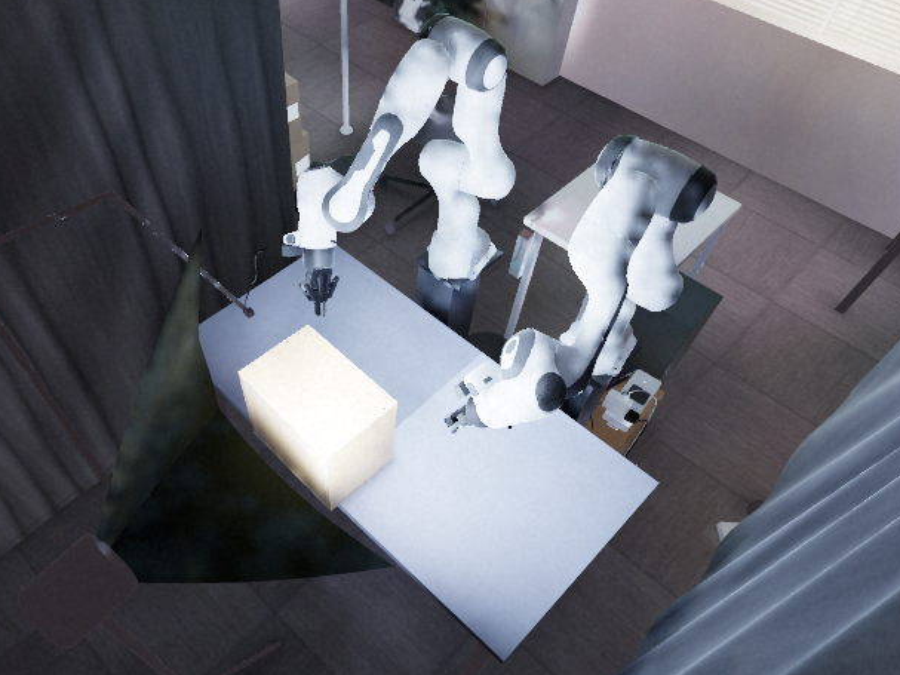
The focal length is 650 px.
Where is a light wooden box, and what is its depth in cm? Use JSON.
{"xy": [331, 396], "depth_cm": 141.7}
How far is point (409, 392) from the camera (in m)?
1.743
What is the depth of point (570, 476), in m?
1.608
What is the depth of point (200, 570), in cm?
119.2
